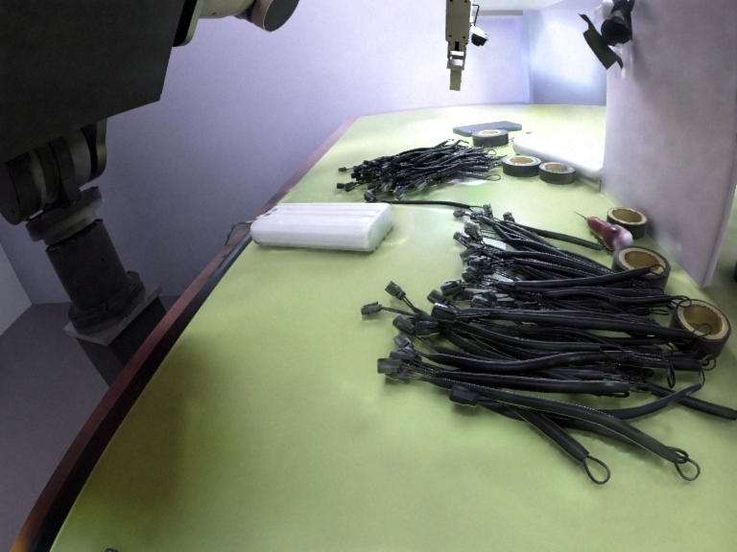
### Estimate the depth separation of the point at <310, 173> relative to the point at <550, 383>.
Approx. 496 mm

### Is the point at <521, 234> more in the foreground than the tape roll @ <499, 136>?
Yep

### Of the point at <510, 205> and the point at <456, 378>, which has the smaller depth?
The point at <456, 378>

